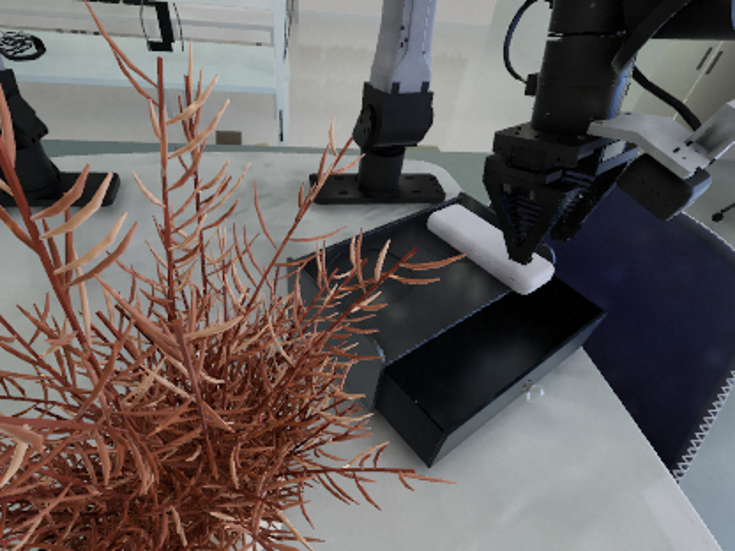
### Say whether the white rounded rectangular block at 484,246 sits closer to the lens than the point at 497,475 does. Write 1 for yes and 0 for no.
0

### Which one's nearer, the reddish-brown artificial plant at 202,445 or the point at 177,223?
the reddish-brown artificial plant at 202,445

### Tell me how far into the scene the point at 352,516 sits, measured from the camera.
293 millimetres

### Between the point at 499,460 and the point at 612,52, which is nearer the lens?
the point at 612,52

### Check: the point at 347,523 nearer than 120 millimetres to camera? Write 1 for yes and 0 for no.
0

### From the camera's point of view, is the point at 207,156 more than 470 millimetres away? Write 1 for yes and 0 for no.
1

### Please estimate how far the white rounded rectangular block at 484,246 lies from the reddish-brown artificial plant at 202,445.
333 millimetres

